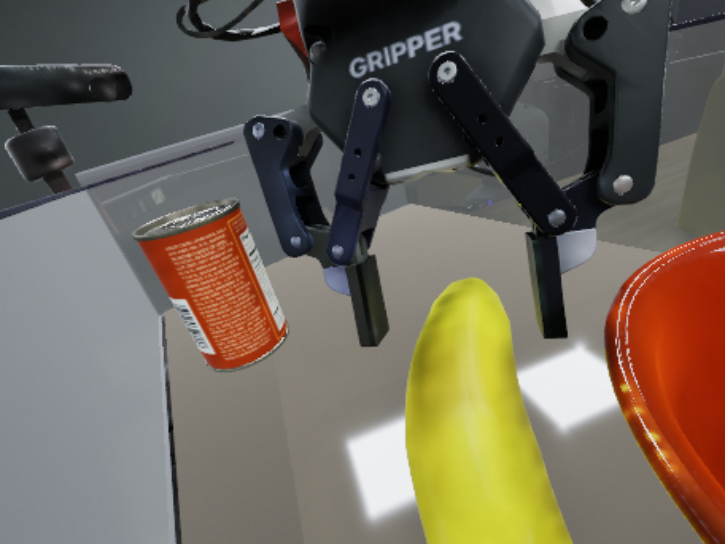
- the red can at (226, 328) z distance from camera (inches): 6.9
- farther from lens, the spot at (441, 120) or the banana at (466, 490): spot at (441, 120)
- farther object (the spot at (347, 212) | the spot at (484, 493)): spot at (347, 212)
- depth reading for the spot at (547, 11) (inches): 19.8
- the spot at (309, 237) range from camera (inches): 5.5
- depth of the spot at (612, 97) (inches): 3.8
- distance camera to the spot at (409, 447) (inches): 3.7
